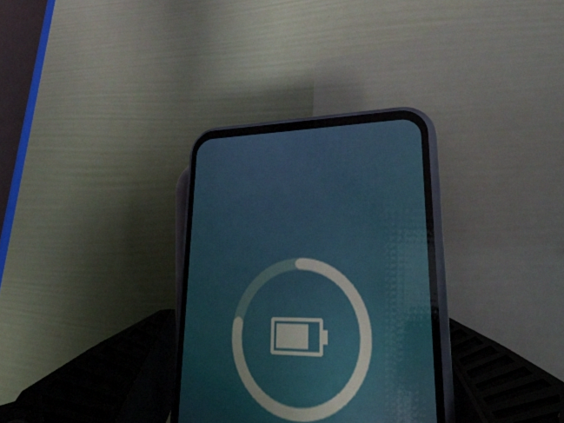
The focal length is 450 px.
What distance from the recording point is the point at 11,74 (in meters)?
0.262

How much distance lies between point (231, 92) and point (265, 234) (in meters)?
0.117

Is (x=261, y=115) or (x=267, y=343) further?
(x=261, y=115)

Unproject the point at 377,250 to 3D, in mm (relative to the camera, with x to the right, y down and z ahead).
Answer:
(24, 10, 114)

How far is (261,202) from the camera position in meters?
0.127

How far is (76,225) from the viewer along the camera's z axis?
228mm

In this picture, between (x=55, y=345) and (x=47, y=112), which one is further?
(x=47, y=112)

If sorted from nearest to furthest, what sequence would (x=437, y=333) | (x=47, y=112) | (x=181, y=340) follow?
(x=437, y=333) < (x=181, y=340) < (x=47, y=112)

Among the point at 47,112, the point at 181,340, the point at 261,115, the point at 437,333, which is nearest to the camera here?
the point at 437,333

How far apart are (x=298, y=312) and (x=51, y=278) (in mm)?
159

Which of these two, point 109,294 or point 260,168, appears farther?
point 109,294

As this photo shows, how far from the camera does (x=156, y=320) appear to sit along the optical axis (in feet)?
0.444

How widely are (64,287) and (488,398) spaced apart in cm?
19.3

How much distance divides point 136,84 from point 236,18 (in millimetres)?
63

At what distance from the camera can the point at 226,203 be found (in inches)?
5.13

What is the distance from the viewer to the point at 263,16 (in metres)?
0.224

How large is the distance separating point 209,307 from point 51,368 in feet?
0.434

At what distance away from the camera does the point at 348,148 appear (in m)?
0.122

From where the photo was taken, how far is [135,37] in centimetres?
24.5

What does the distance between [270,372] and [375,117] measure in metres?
0.072

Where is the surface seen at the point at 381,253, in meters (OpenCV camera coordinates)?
(0.025, 0.010, 0.114)

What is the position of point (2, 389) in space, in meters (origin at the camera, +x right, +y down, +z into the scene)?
(-0.132, 0.084, 0.219)

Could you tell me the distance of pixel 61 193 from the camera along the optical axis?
235 mm
